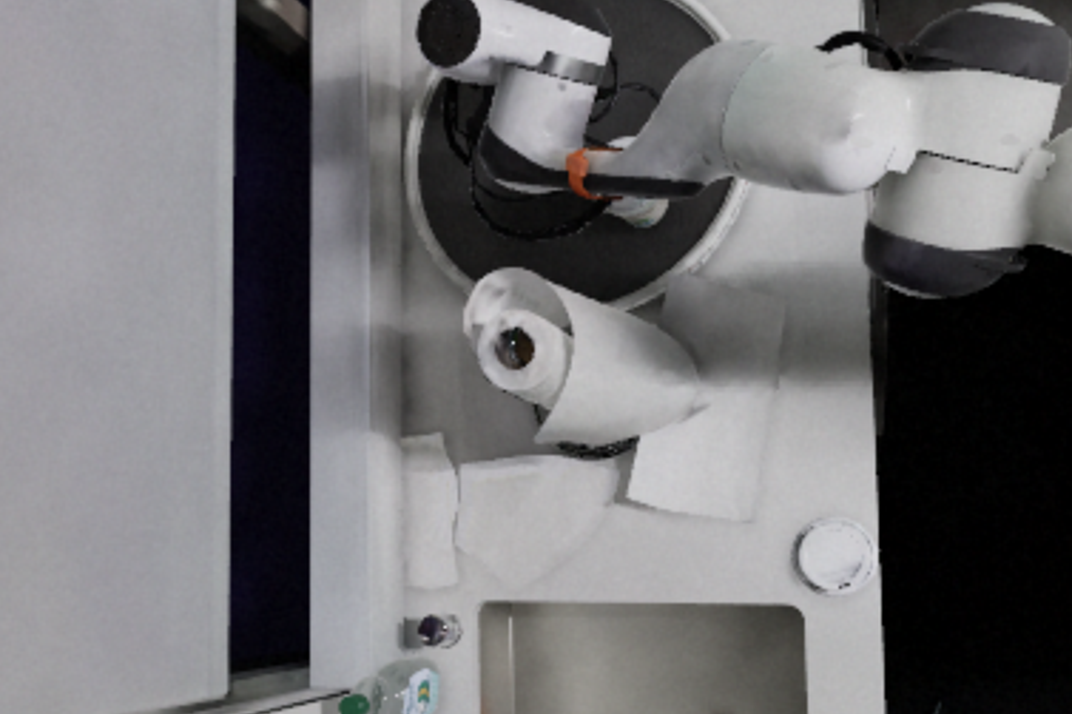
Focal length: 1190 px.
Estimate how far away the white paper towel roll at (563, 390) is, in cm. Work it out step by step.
Real span ≈ 16.3 cm
Endpoints: (541, 443), (600, 304)
Span in the image = √((600 − 541)² + (443 − 304)²) = 151 px
Depth = focal length × real span / span in the image = 1190 × 16.3 / 151 = 128.5 cm
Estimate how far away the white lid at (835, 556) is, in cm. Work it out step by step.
Real span ≈ 9.5 cm
Endpoints: (790, 556), (878, 556)
Span in the image = 878 − 790 = 88 px
Depth = focal length × real span / span in the image = 1190 × 9.5 / 88 = 128.5 cm
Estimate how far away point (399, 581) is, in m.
1.565
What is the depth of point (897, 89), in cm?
88.0
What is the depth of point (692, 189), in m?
1.019
